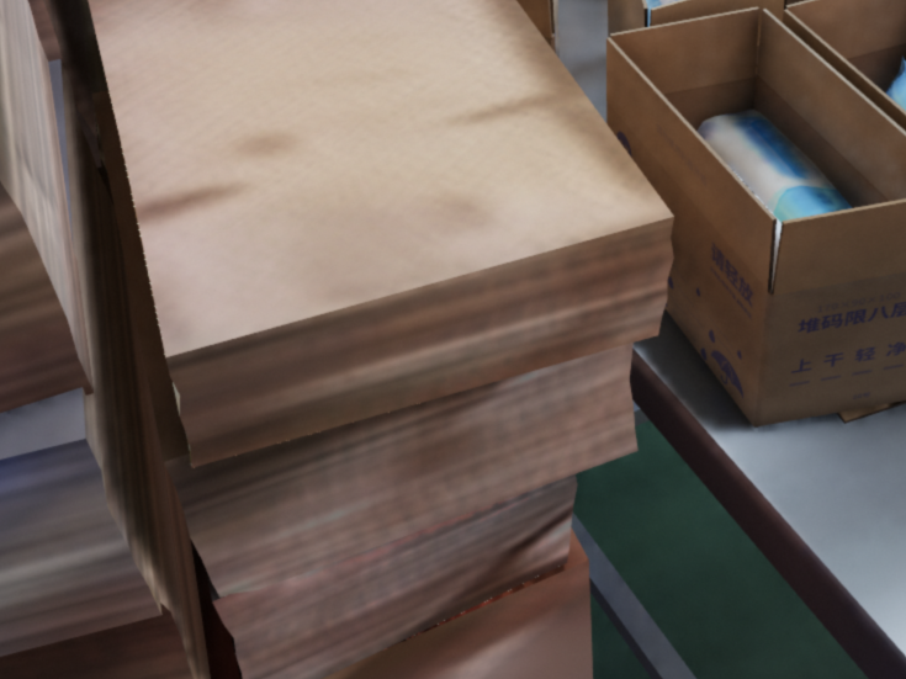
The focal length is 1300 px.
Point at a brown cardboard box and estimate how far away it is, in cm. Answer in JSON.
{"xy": [822, 311], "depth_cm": 62.8}
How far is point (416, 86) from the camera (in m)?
0.57
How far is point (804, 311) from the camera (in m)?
0.63
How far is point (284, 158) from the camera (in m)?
0.55
